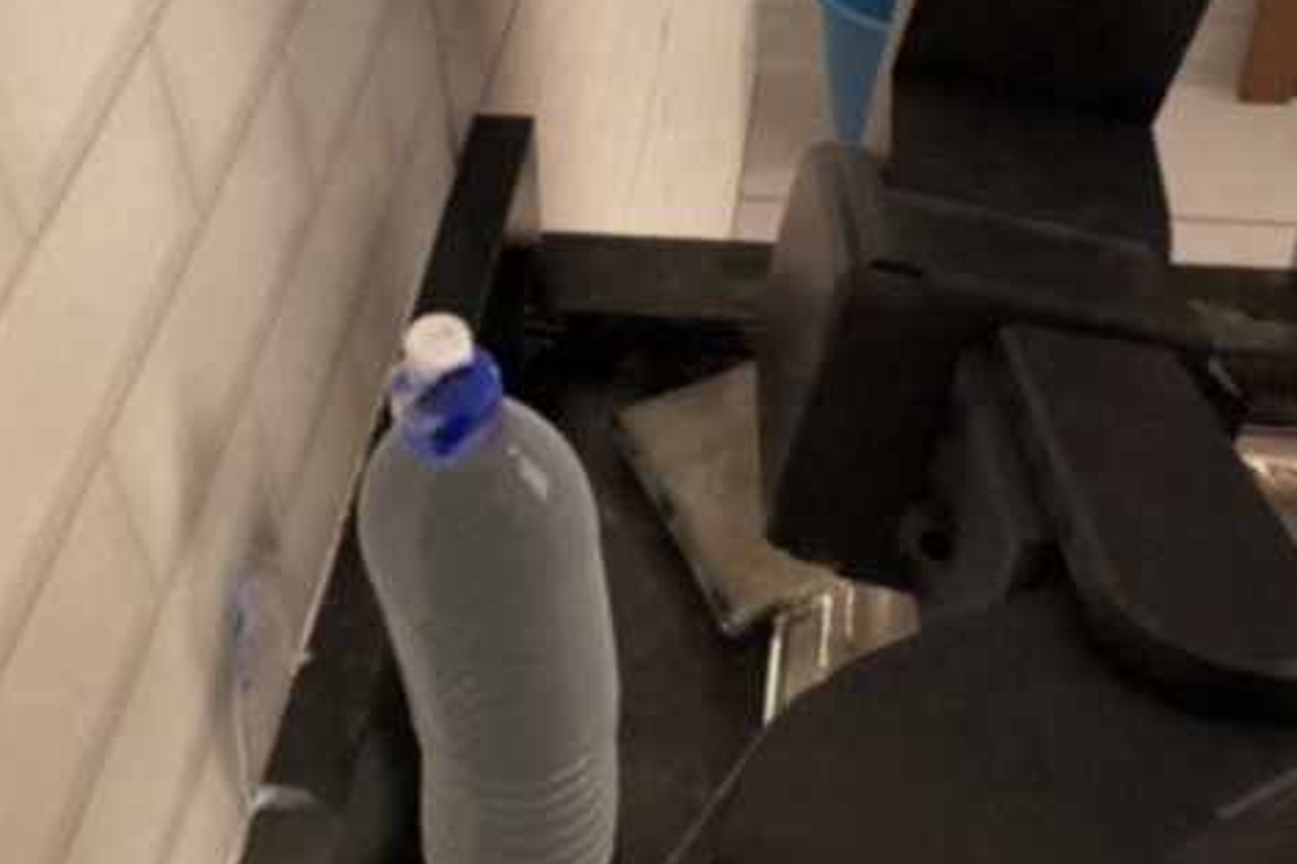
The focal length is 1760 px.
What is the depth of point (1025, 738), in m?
0.275
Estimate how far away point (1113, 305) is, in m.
0.436
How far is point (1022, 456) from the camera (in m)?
0.372
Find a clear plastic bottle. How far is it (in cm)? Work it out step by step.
Pixel: (522, 793)
Edges: (406, 687), (614, 644)
Apparent size = √((614 - 406)² + (687 - 644)²) = 212 px
Actual size ≈ 6.0 cm
Depth = focal length · actual size / apparent size = 1760 · 6.0 / 212 = 49.8 cm
